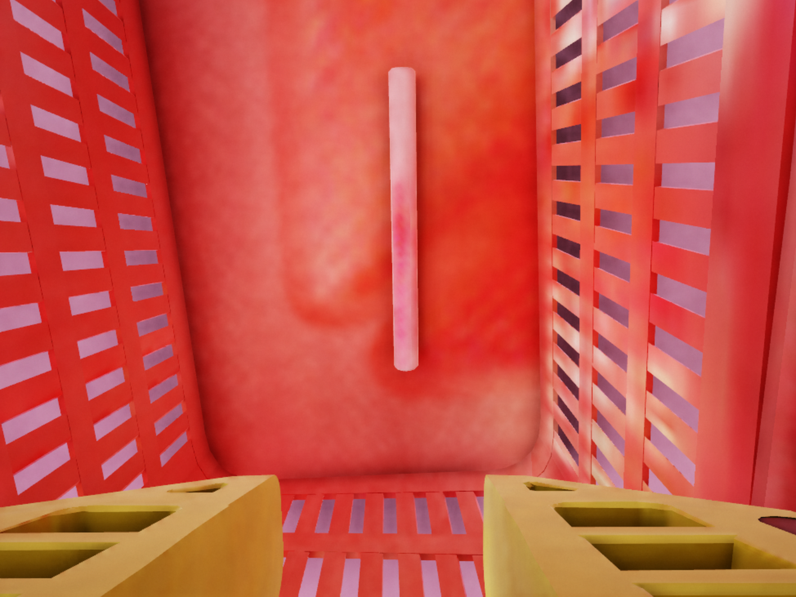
### Which way is pixel <323, 175> from the fingertips, left or right, and how far? (Unit: inches)
0.9 to the left

### I want to touch the pink tube at <408, 199>. How should I move, in my own frame? (Unit: inches)
0.1 to the right, then 1.3 up, then 3.5 forward

### Left/right offset of pixel <494, 373> with respect to the end effector? (Unit: inches)
1.1 to the right

### Quick one: in the hand's frame, is pixel <71, 255> up or down from the tool line, and how far? (Unit: inches)
0.6 up

### How far do I shift left or right to line up with pixel <71, 255>? (Unit: inches)
3.9 to the left

